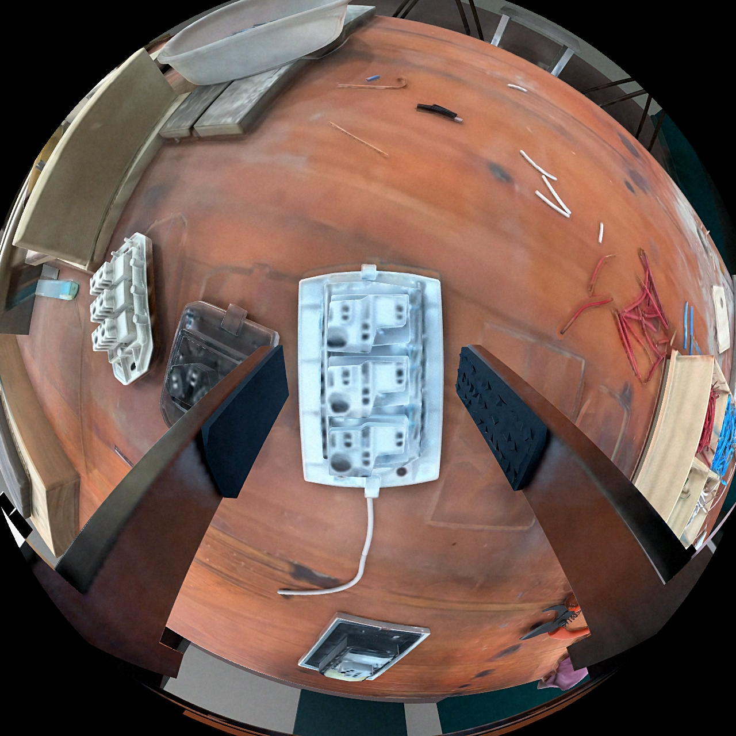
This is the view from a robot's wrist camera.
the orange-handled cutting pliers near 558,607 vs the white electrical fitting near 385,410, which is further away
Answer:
My answer is the orange-handled cutting pliers.
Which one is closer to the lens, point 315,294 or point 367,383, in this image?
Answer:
Point 367,383 is nearer the lens.
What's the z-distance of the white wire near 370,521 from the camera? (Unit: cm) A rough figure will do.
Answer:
Roughly 14cm from the viewpoint.
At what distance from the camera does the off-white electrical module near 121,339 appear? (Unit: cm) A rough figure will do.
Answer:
I'd say 12cm.
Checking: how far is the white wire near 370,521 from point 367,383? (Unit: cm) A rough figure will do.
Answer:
Around 9cm, point to point.
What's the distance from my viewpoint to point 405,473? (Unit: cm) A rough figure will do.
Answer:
It's roughly 13cm from the lens.
